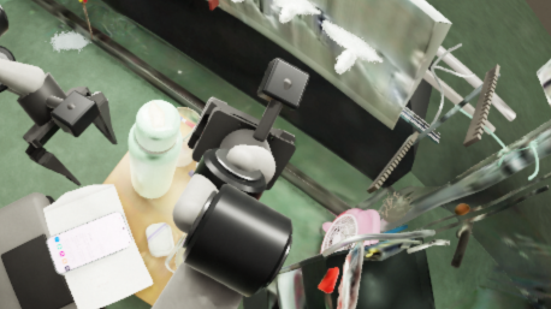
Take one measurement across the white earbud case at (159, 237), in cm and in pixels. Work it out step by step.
Real span ≈ 6.1 cm
Endpoints: (157, 223), (163, 256)
Span in pixels = sqrt((163 - 157)^2 + (256 - 223)^2) = 34 px
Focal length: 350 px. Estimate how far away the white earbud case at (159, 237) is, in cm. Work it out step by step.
Distance = focal length * real span / span in pixels = 350 * 6.1 / 34 = 62.8 cm
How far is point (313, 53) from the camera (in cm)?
65.0
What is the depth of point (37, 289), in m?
0.739
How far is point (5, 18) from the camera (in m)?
0.312
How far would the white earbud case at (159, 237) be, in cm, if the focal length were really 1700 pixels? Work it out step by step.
Distance = focal length * real span / span in pixels = 1700 * 6.1 / 34 = 305.0 cm
